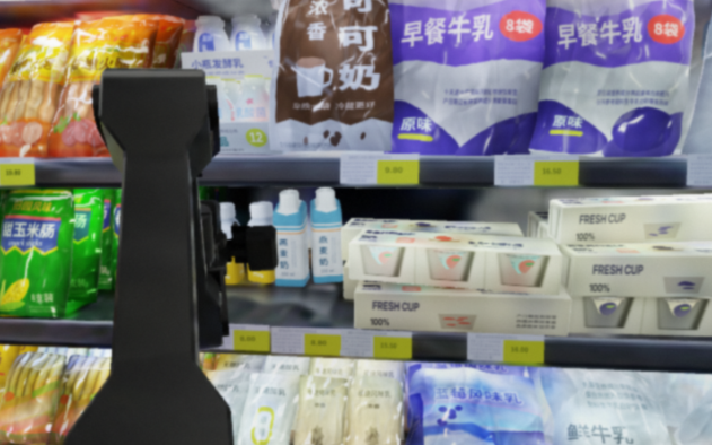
quick check: the cream pouch at (316, 415) or the brown chocolate milk bag at (314, 81) closer to cam?
=> brown chocolate milk bag
If you measured straight from the cream pouch at (316, 415) to the yogurt cup pack at (491, 305) with a ruler, what would you get? (Unit: cm) Roughly is fine. Just the number.
=> 31
Compared with the surface at (331, 413), is the yogurt cup pack at (491, 305) closer to the camera?
=> Yes.
